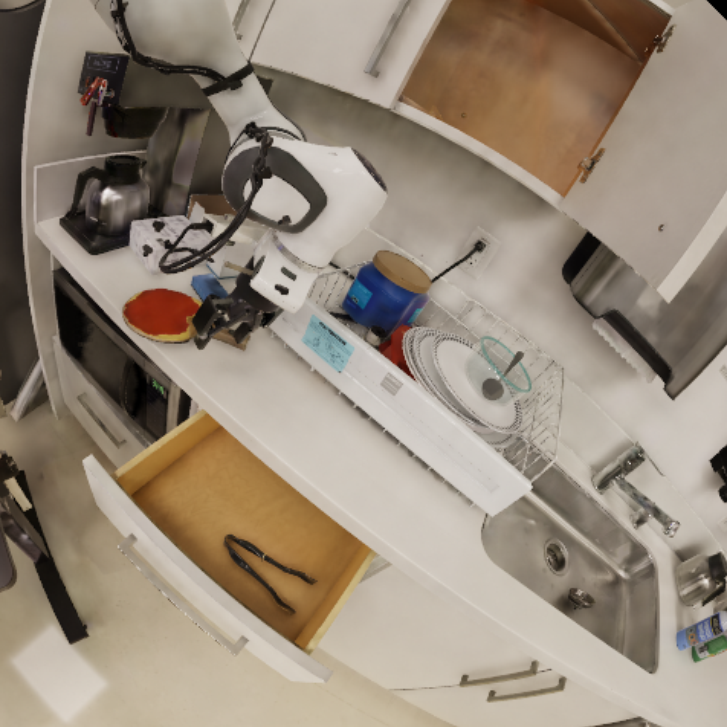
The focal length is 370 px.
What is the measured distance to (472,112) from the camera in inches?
28.11

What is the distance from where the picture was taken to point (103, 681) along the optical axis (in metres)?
0.606

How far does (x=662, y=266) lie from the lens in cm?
23.0

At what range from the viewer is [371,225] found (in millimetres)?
980

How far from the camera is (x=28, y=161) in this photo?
527 mm

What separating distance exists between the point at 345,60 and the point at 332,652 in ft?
4.933

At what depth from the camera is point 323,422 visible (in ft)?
2.036

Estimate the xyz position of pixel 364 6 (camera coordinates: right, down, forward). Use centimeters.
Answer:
(2.2, -63.1, 44.9)

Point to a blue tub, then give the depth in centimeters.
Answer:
[364, 292], 83.1 centimeters

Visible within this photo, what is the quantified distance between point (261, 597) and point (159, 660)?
73.0 centimetres

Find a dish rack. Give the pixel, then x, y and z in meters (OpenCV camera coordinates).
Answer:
(436, 422), at (0.114, 0.090, 0.571)

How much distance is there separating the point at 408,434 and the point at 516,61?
85.3cm

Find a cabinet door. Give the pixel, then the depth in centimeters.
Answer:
(356, 22), 47.0 centimeters

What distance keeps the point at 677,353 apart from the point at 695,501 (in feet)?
2.180

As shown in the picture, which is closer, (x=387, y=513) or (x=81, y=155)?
(x=387, y=513)

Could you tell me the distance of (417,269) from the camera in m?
0.886

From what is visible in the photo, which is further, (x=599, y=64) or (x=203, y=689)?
(x=203, y=689)

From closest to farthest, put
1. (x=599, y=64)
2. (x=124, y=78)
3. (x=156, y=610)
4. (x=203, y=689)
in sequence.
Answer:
(x=124, y=78) < (x=599, y=64) < (x=203, y=689) < (x=156, y=610)

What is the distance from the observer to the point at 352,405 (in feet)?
2.237

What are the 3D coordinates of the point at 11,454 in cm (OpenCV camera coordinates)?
(-131.0, 32.0, 91.8)
